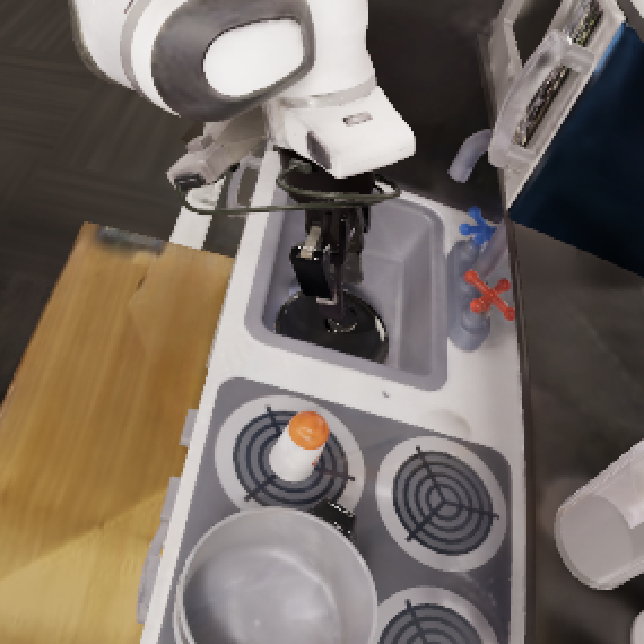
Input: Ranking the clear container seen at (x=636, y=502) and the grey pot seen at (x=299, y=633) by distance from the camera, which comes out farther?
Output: The grey pot
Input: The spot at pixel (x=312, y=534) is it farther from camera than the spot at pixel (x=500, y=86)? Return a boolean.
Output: False
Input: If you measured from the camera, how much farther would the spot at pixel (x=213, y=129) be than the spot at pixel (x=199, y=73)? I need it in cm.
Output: Roughly 16.8 cm
